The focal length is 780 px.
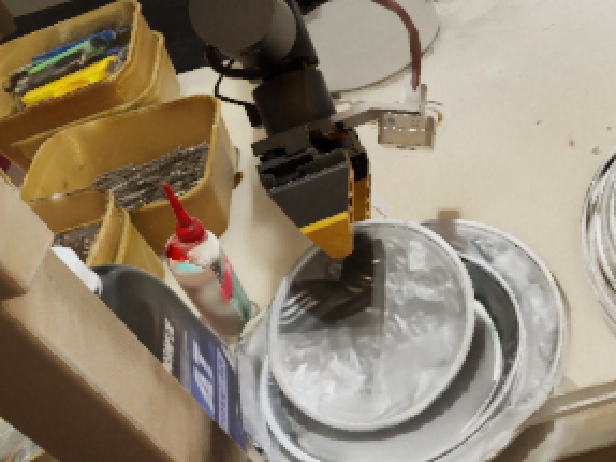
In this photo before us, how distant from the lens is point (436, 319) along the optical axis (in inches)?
23.45

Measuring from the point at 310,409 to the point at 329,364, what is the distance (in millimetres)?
36

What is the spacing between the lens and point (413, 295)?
611mm

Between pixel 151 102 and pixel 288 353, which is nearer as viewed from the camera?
pixel 288 353

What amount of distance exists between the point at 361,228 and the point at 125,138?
0.376 m

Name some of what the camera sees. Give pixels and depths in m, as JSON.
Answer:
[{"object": "round silver-grey disc", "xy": [415, 310], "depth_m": 0.605}, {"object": "tan bin", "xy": [155, 71], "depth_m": 0.943}]

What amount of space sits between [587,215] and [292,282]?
25.2 centimetres

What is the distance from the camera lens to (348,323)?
0.623 meters

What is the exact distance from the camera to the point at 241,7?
544mm

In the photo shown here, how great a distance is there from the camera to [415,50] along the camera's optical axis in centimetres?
60.4

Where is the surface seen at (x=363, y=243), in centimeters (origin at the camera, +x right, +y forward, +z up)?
(4.6, 64.6, -1.1)

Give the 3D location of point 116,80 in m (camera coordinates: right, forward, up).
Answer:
(-0.192, 0.898, 0.159)

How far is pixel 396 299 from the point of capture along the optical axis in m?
0.615

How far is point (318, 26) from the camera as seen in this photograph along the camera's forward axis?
102.4 centimetres

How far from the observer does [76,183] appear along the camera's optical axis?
945 millimetres

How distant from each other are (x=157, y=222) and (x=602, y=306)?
0.423 meters
